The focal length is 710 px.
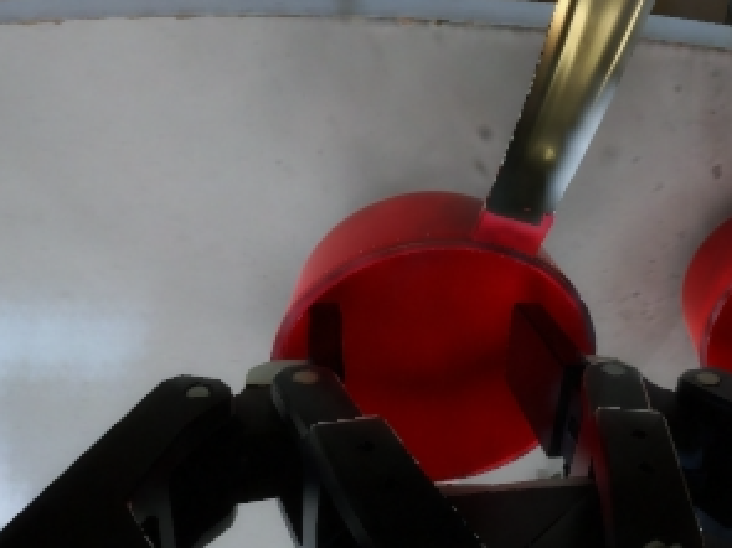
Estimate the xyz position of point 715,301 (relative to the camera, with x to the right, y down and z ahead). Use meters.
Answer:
(0.100, 0.009, 0.187)

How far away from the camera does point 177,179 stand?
19.6 centimetres

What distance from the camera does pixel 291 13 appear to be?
172 millimetres

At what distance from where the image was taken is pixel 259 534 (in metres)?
0.289

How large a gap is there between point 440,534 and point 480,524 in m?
0.015

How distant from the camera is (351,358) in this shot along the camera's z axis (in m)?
0.192

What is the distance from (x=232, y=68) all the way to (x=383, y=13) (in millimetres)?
42

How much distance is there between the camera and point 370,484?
0.287 feet

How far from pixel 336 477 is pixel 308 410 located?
0.023 m

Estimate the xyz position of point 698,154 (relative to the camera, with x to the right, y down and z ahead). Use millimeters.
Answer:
(99, -34, 195)

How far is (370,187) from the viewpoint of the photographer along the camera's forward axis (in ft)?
0.652

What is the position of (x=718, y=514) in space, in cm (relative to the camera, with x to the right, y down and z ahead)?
(6.8, 4.6, 12.0)

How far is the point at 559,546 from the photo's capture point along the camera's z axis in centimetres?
8.6

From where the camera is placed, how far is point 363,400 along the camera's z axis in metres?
0.190

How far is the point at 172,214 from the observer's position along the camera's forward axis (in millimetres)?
202
